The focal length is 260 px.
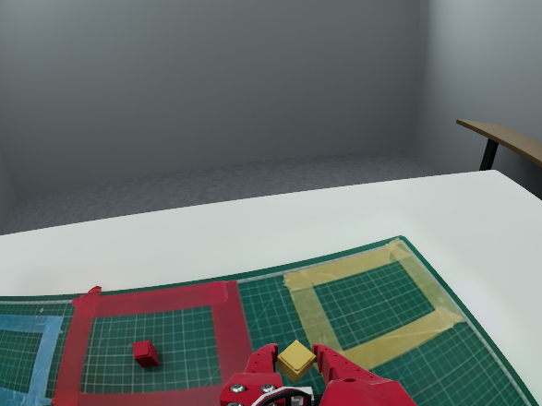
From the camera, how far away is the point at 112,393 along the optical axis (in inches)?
5.78

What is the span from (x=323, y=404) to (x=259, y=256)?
244 mm

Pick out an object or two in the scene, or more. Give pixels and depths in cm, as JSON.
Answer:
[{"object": "red block", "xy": [145, 358], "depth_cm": 16.7}, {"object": "yellow block", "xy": [291, 366], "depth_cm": 12.0}]

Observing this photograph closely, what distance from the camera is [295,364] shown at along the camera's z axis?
12.0cm

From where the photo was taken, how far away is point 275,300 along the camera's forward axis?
0.243m

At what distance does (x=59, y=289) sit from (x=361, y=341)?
35.3 cm

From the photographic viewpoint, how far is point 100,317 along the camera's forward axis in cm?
21.2

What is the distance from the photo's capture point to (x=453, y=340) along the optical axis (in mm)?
180

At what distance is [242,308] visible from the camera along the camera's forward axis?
234mm

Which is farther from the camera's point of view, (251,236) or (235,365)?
(251,236)

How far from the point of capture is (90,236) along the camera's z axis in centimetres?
33.2

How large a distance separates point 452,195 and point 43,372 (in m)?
0.665

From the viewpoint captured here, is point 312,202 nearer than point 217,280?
No

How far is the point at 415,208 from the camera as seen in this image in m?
0.381

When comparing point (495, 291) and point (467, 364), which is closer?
point (467, 364)

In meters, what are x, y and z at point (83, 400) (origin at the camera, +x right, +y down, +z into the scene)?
(-0.163, 0.168, 0.133)

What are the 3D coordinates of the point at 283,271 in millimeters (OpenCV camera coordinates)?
(14, 75, 276)

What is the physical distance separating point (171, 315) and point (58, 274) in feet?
0.640
